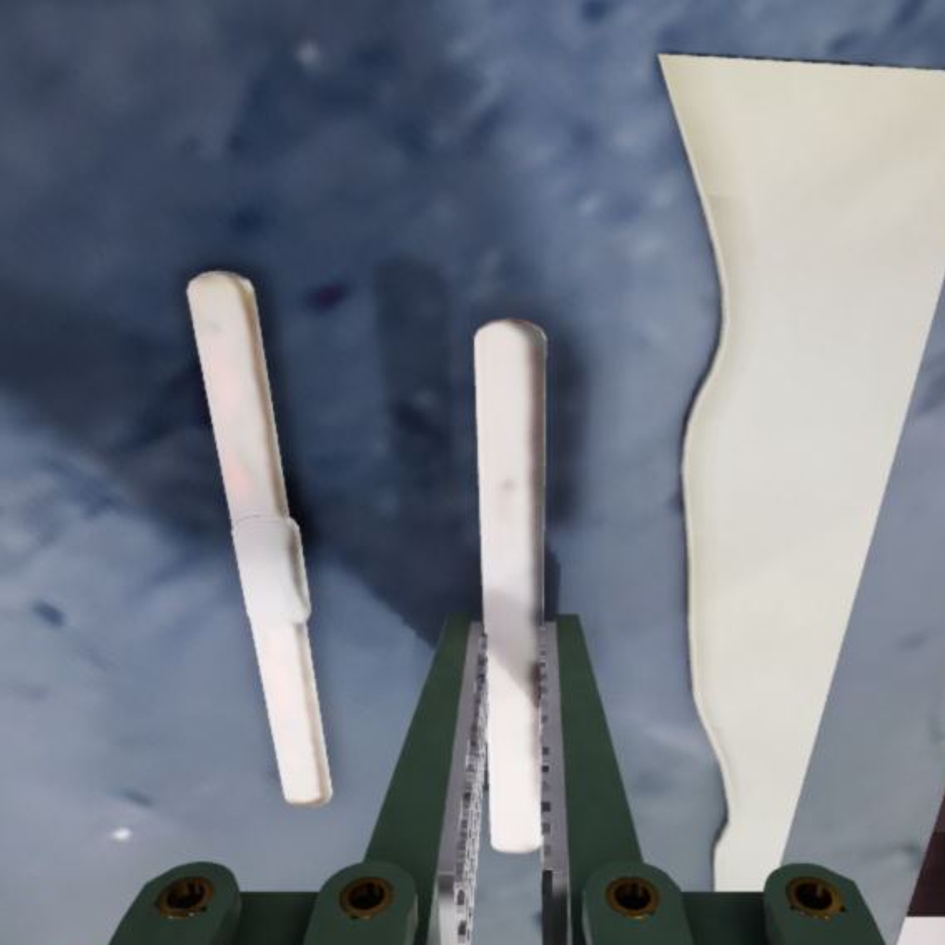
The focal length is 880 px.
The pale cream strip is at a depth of 17 cm.
